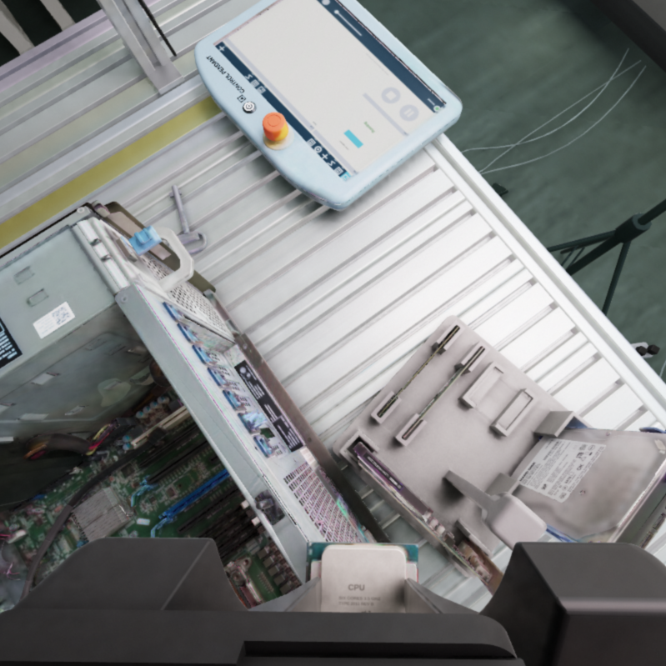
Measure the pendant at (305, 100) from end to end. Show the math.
True size ≈ 23.3 cm
Edges: (256, 147), (385, 28)
Apparent size = √((385 − 256)² + (147 − 28)²) = 176 px
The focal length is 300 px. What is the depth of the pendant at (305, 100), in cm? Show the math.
Depth = focal length × true size ÷ apparent size = 300 × 23.3 ÷ 176 = 39.7 cm
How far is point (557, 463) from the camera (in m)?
0.286
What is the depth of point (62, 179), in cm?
40.8
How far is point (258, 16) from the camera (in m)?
0.399
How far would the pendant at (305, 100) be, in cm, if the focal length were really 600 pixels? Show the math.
Depth = focal length × true size ÷ apparent size = 600 × 23.3 ÷ 176 = 79.4 cm
